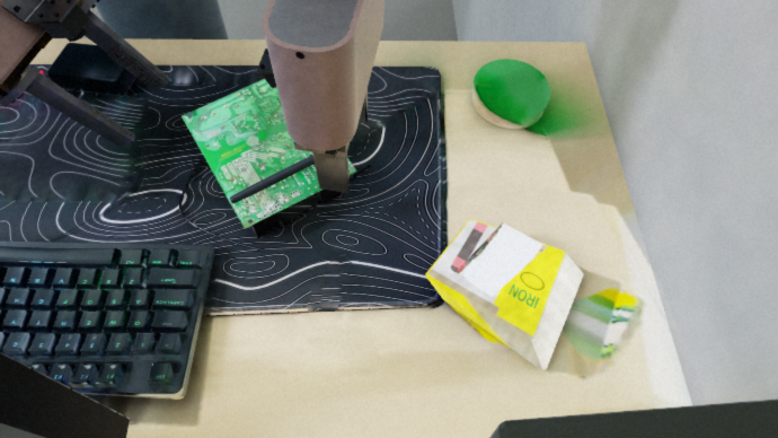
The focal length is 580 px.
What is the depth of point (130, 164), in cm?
58.0
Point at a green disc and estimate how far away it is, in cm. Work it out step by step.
Position in the image: (496, 98)
Endpoints: (472, 88), (548, 99)
Size in the image = √((548 - 472)² + (99 - 88)²) = 77 px
True size ≈ 8.6 cm
Depth = focal length × true size / size in the image = 580 × 8.6 / 77 = 64.8 cm
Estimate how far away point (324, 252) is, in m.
0.548
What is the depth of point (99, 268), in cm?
50.4
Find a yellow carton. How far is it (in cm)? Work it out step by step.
Position in the image: (486, 286)
Endpoints: (453, 239), (565, 320)
Size in the image = √((565 - 453)² + (320 - 239)²) = 138 px
True size ≈ 12.5 cm
Depth = focal length × true size / size in the image = 580 × 12.5 / 138 = 52.5 cm
